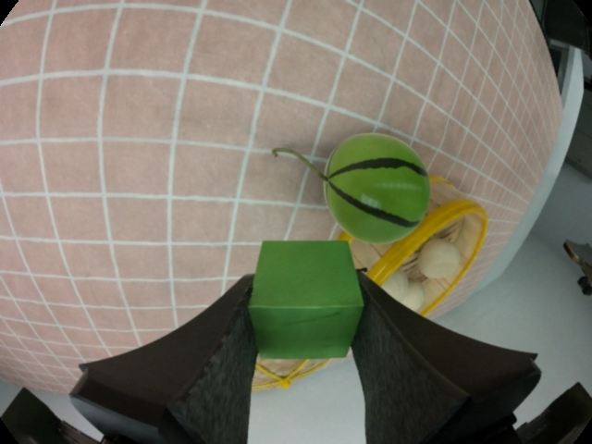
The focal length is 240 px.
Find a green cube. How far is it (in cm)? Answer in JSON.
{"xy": [290, 302], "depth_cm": 6.8}
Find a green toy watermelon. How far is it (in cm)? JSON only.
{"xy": [355, 189], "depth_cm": 13.1}
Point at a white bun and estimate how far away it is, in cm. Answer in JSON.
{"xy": [433, 265], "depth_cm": 23.9}
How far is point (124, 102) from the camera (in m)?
0.10
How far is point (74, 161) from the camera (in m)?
0.10
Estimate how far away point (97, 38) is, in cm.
7.3
